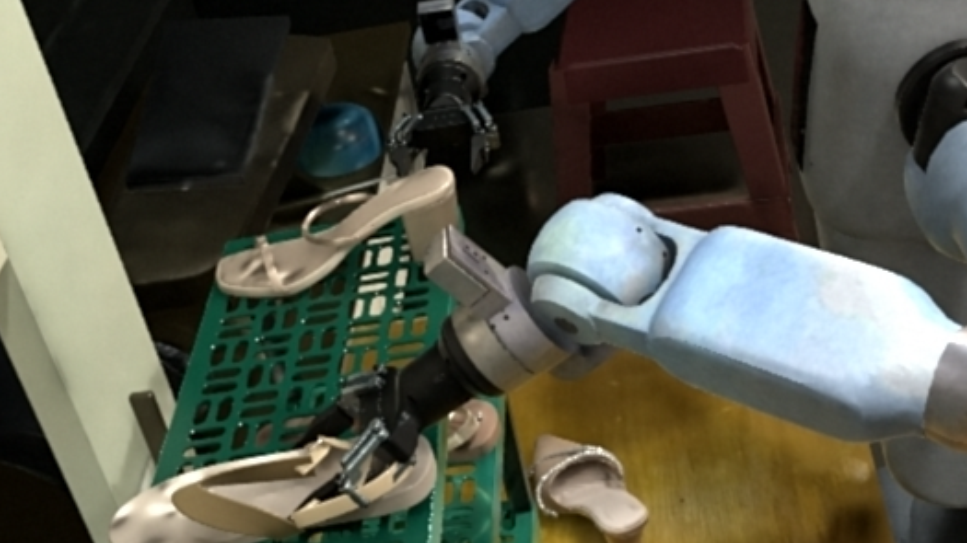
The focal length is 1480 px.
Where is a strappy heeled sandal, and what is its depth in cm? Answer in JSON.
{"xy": [249, 271], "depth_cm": 143.2}
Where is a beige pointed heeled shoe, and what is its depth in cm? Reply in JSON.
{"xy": [573, 483], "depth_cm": 175.2}
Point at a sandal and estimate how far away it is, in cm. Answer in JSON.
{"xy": [199, 518], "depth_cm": 107.1}
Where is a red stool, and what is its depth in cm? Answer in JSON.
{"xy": [721, 37], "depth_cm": 252.0}
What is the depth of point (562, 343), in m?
1.035
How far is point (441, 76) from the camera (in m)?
1.592
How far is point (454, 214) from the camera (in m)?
1.369
